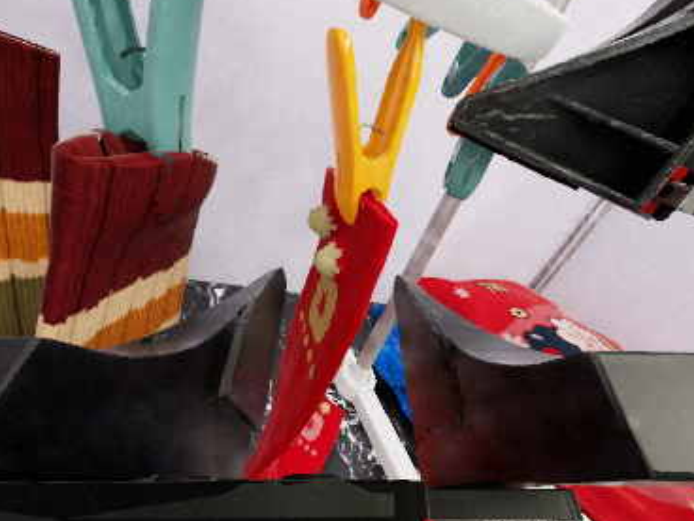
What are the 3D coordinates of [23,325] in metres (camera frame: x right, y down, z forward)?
(-0.127, 0.026, 0.132)

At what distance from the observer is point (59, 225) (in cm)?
7.6

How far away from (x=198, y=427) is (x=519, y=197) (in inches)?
30.82

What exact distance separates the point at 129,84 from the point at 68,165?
34 millimetres

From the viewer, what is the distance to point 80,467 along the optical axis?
4.0cm

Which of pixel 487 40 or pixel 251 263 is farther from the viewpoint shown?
pixel 251 263

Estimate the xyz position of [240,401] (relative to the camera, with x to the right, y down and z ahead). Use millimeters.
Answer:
(-28, 37, 88)

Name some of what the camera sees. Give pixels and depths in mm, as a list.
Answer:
- red sock (347,304): 126 mm
- white oval hanger (498,44): 107 mm

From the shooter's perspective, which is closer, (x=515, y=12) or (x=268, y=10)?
(x=515, y=12)

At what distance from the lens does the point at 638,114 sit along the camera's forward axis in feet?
0.412

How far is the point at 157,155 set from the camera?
8.9 cm

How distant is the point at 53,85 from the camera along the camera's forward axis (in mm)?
105

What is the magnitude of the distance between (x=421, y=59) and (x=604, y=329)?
0.905 m

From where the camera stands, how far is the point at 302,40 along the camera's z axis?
41.7cm

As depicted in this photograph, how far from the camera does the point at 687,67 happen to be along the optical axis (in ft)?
0.383

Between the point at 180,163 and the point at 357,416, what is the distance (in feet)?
1.433

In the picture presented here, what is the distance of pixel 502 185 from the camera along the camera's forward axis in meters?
0.676

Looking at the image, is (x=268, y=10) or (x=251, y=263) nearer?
(x=268, y=10)
